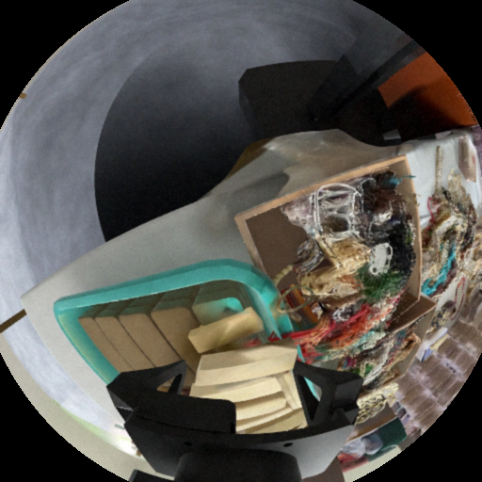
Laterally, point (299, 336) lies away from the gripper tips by 55 millimetres right.
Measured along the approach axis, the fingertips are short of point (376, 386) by 107 millimetres.
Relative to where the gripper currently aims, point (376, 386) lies 301 millimetres right and 201 millimetres down.
